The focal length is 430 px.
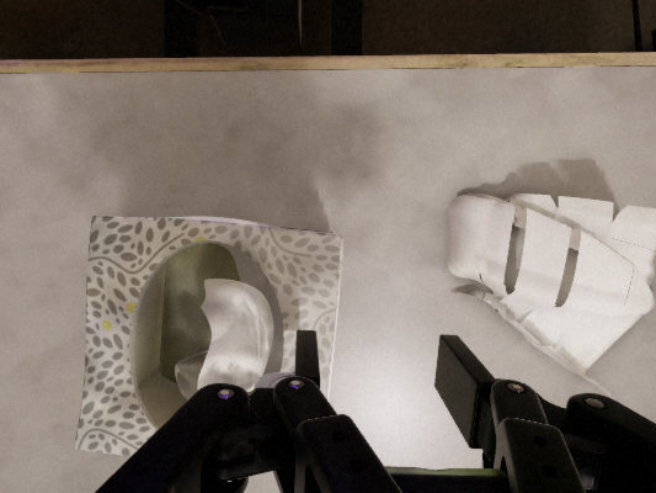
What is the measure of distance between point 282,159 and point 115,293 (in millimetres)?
166

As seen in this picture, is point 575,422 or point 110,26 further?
point 110,26

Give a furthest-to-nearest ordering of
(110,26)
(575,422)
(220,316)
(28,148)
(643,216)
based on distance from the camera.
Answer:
1. (110,26)
2. (28,148)
3. (643,216)
4. (220,316)
5. (575,422)

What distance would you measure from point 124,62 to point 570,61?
1.071 feet

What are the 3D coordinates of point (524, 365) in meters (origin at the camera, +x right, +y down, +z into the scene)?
(0.147, 0.089, 0.328)

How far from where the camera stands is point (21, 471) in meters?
0.320

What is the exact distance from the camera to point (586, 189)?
325 millimetres

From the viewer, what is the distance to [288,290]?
0.190m

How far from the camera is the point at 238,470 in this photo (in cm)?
10.8

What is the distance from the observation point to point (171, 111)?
0.314 metres

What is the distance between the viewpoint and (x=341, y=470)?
0.259ft

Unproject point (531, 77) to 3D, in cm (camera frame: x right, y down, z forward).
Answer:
(14.9, -12.4, 32.1)

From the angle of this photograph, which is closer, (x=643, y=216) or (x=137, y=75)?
(x=643, y=216)

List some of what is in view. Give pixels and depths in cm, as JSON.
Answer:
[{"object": "white tissue", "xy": [479, 222], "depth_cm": 29.9}]

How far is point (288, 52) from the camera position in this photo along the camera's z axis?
105.9cm

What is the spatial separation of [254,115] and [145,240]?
160 millimetres

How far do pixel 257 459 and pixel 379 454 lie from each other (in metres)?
0.246

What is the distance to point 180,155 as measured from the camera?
1.035 feet
